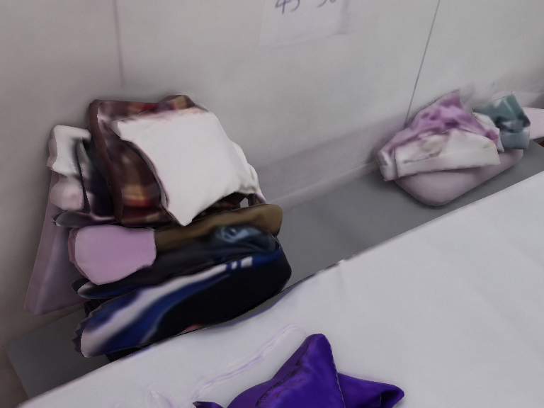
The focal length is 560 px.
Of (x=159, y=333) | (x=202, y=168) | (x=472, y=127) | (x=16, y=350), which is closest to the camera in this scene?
(x=159, y=333)

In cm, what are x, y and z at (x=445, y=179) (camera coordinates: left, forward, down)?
(-55.5, 178.0, -7.8)

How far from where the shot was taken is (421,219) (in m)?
1.755

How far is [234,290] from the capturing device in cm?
101.3

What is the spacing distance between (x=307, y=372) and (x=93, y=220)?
1.489 feet

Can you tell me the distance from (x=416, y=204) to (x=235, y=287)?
96.7 cm

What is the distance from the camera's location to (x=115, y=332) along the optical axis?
0.944m

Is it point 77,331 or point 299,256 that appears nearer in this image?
point 77,331

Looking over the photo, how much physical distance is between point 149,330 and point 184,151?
33.0 cm

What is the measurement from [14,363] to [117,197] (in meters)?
0.528

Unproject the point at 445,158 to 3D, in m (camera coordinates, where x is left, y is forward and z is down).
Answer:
(-0.560, 1.790, -0.147)

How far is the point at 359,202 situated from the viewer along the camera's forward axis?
69.76 inches

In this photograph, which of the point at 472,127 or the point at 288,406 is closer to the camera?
the point at 288,406

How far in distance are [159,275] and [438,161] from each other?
1125 millimetres

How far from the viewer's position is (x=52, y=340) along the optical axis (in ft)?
4.201

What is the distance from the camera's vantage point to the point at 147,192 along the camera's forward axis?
0.985 meters

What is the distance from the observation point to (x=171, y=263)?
998 millimetres

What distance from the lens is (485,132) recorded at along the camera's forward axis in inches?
73.82

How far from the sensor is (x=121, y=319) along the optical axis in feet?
3.120

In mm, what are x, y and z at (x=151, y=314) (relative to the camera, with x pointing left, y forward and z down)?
(206, 948, 189)

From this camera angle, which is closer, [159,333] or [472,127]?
[159,333]

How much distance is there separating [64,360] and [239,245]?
52.1 cm

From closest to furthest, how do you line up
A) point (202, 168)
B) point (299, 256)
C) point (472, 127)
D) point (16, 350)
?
point (202, 168) < point (16, 350) < point (299, 256) < point (472, 127)
